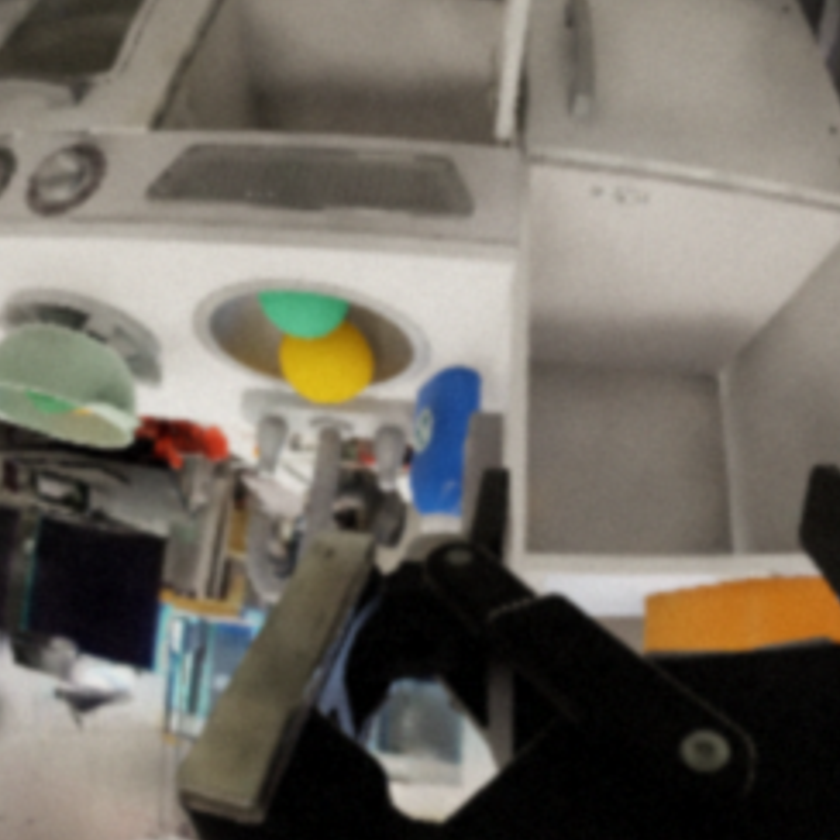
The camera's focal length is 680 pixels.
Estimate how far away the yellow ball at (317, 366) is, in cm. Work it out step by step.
True size ≈ 6.4 cm
Opposite edges: (284, 375), (371, 354)
Size in pixels = √((371 − 284)² + (375 − 354)²) = 89 px
Depth = focal length × true size ÷ size in pixels = 680 × 6.4 ÷ 89 = 48.9 cm
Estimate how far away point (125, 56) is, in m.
0.395
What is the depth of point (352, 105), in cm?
58.1
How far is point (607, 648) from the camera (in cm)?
8.0
